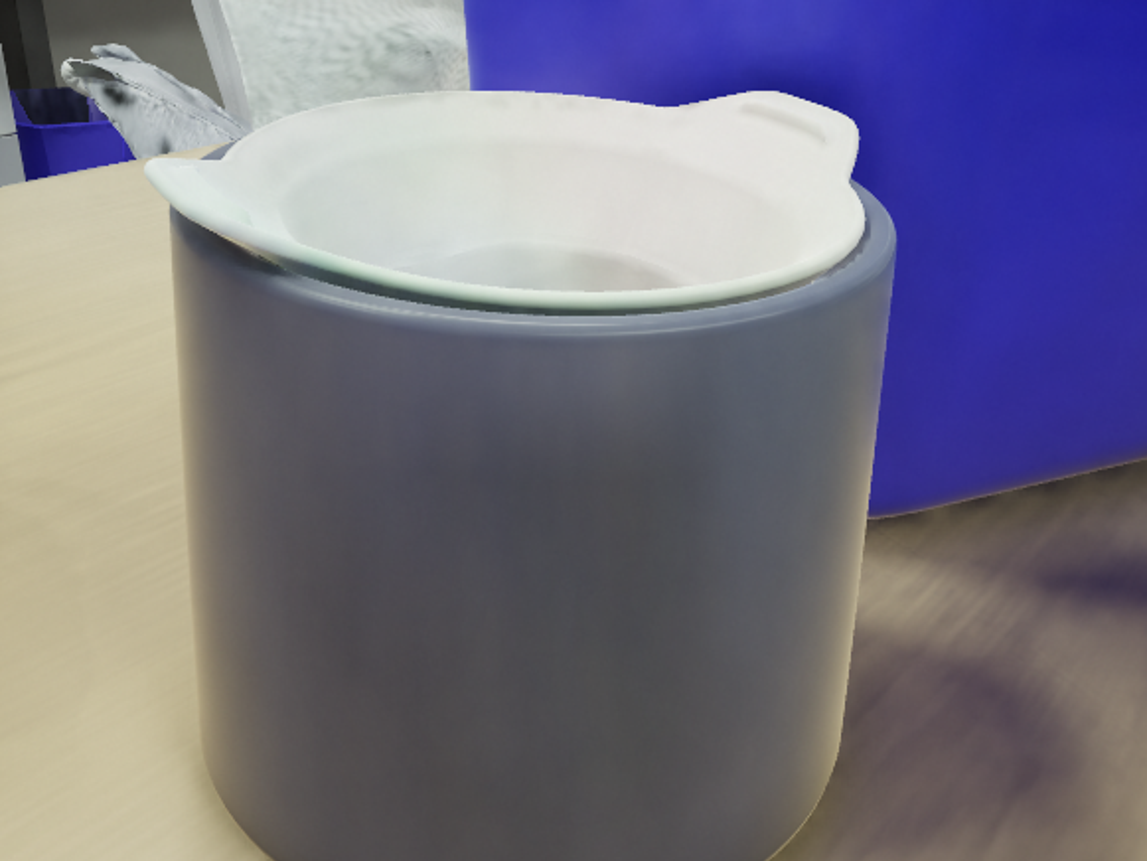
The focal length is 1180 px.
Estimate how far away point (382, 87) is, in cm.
63.4
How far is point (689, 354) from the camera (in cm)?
11.2
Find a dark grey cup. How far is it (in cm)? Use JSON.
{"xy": [506, 745], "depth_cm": 12.8}
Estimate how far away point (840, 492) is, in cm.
13.6
